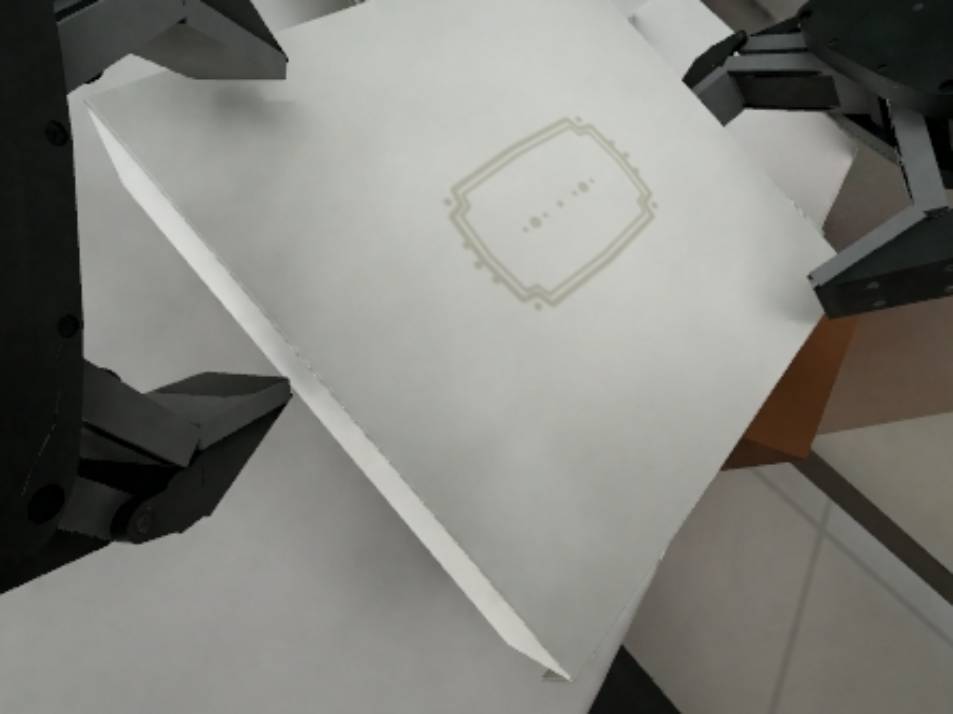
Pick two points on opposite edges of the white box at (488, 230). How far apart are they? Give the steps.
Actual size ≈ 19.3 cm
Opposite edges: (312, 19), (705, 488)
Size in the image = √((705 - 312)² + (488 - 19)²) = 612 px
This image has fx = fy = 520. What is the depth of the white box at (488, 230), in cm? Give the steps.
Depth = focal length · actual size / size in the image = 520 · 19.3 / 612 = 16.4 cm
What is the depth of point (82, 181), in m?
0.246
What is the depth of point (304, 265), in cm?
14.0
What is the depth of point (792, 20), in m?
0.234
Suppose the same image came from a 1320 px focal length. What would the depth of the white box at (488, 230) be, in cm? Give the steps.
Depth = focal length · actual size / size in the image = 1320 · 19.3 / 612 = 41.6 cm
